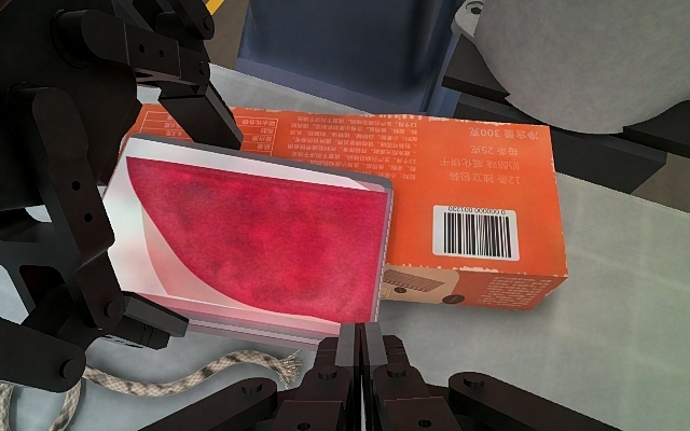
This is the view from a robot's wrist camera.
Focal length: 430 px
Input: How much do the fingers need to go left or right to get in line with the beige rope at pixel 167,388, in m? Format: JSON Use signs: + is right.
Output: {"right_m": -0.096}
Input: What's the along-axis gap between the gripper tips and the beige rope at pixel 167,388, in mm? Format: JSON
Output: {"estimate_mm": 63}
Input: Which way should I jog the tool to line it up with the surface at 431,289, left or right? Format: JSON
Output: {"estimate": "right"}
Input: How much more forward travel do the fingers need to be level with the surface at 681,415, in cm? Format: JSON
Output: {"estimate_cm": 6.4}
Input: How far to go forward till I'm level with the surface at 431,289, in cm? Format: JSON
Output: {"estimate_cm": 7.3}
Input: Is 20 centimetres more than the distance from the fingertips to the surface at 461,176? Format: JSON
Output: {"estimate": true}
